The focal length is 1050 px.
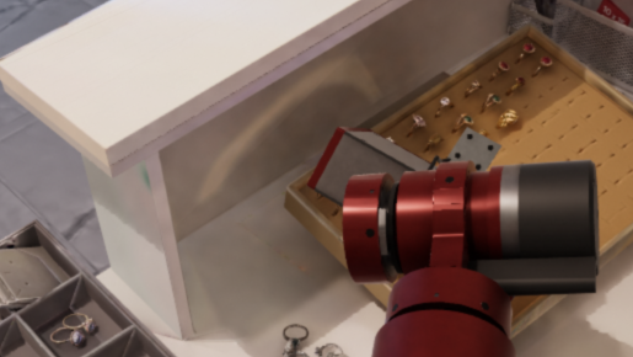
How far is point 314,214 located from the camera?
2.720 feet

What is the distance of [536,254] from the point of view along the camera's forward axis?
507mm

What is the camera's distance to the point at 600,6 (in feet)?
3.445

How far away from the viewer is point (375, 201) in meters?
0.529

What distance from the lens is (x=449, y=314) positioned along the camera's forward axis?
46.1 centimetres

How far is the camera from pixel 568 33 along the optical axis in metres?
1.076

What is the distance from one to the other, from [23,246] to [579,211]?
1.600ft

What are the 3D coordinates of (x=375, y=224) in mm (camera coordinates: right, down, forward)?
(28, 23, 525)

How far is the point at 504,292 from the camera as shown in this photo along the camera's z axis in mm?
491

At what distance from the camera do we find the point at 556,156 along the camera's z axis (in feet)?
2.977

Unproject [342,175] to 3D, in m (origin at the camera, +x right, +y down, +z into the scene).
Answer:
(0.016, -0.001, 0.692)

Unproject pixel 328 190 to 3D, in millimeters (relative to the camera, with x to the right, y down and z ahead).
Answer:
(7, 8, 694)

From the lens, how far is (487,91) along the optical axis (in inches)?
37.07

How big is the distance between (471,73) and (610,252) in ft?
0.658
